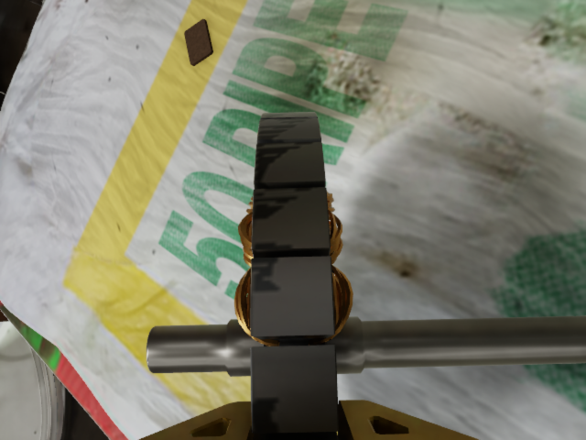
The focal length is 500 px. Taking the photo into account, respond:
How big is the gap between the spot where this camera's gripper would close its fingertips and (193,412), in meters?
0.179

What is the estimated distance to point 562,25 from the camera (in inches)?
7.22

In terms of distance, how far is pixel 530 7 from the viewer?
0.625 ft

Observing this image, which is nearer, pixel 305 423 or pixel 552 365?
pixel 305 423

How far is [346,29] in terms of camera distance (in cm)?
23.3

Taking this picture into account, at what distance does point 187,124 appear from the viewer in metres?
0.282

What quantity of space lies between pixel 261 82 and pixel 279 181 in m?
0.180

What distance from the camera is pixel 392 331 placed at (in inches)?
5.17

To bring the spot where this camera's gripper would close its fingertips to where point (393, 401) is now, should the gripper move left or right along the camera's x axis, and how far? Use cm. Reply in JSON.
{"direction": "right", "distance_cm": 3.9}

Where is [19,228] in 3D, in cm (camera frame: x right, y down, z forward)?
(-19.8, 0.6, 35.9)

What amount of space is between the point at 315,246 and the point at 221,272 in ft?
0.587

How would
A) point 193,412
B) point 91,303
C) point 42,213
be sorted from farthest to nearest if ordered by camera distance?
point 42,213 > point 91,303 > point 193,412

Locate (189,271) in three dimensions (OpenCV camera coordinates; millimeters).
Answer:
(-55, 28, 265)

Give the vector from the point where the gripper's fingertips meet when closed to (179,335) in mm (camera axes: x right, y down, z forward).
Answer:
(-31, -6, 41)

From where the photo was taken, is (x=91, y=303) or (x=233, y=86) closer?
(x=233, y=86)

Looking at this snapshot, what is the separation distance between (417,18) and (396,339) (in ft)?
0.487

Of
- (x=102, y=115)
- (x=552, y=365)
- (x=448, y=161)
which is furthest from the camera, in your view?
(x=102, y=115)

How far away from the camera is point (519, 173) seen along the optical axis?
7.26 inches

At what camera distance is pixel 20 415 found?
77.1cm

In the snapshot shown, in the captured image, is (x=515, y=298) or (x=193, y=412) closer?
(x=515, y=298)

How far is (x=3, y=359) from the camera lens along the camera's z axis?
811 mm

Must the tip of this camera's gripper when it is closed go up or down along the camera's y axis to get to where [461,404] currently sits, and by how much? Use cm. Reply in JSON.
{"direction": "down", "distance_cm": 3.2}

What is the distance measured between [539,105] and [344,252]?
0.095m

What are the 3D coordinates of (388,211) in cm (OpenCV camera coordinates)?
(4.1, -0.4, 21.0)

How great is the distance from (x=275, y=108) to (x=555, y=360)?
0.558 ft

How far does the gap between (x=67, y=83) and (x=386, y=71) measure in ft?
0.798

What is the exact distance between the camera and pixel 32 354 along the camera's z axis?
0.796 metres
